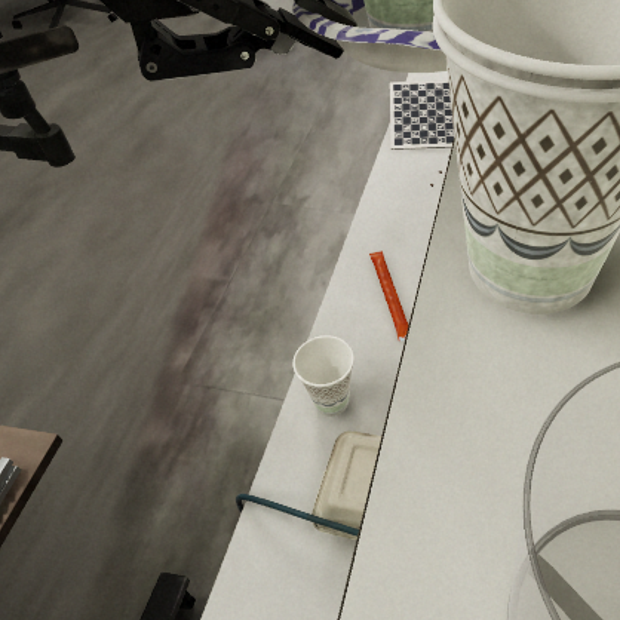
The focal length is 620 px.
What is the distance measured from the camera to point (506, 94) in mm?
168

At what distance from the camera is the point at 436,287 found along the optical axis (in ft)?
0.873

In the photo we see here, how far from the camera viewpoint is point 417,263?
1.175 meters

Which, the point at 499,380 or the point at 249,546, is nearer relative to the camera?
the point at 499,380

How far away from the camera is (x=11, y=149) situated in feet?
2.646

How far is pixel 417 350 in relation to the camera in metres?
0.246

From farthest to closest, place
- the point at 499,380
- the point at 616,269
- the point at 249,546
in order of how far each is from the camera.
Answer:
1. the point at 249,546
2. the point at 616,269
3. the point at 499,380

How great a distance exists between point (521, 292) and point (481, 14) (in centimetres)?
10.7

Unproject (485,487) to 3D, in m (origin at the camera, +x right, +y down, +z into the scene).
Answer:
(0.060, 0.059, 0.207)

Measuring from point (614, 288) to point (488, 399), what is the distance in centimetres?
8.1

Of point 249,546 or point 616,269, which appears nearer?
point 616,269

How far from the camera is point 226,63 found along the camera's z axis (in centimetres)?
33.1

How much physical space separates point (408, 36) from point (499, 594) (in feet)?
0.793

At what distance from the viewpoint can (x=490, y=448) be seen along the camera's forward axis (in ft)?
0.705

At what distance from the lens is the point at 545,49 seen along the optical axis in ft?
0.736

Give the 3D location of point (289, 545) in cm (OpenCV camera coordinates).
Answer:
(-2.0, 31.7, 87.6)

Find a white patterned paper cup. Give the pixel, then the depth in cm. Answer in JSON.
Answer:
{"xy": [527, 163], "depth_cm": 18.3}

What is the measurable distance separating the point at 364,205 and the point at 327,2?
97.8 centimetres
